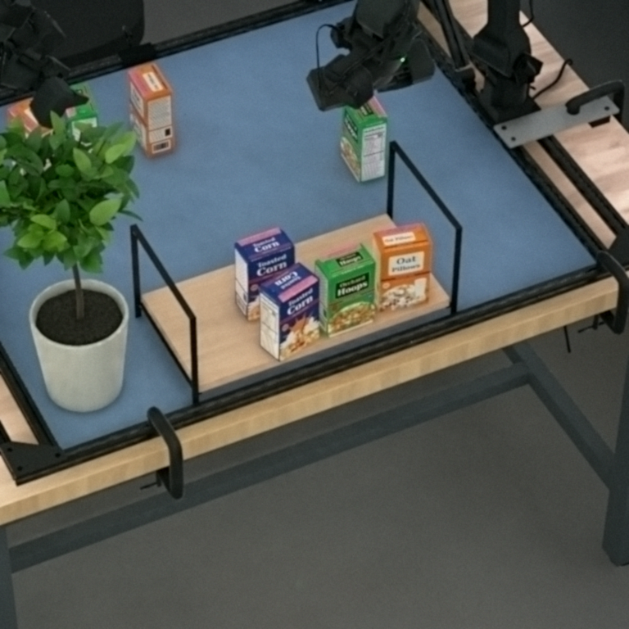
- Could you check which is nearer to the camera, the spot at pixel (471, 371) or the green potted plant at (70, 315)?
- That would be the green potted plant at (70, 315).
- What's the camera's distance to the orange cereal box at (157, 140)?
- Depth: 12.8 ft.
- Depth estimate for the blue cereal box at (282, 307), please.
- Looks like 11.4 ft.
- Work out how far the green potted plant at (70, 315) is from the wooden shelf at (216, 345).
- Approximately 0.7 ft.
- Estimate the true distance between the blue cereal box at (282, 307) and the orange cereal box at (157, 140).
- It's about 1.7 ft.
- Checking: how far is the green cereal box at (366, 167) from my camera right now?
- About 12.6 ft.
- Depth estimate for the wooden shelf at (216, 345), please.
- About 11.7 ft from the camera.
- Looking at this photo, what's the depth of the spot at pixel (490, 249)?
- 12.4 ft from the camera.
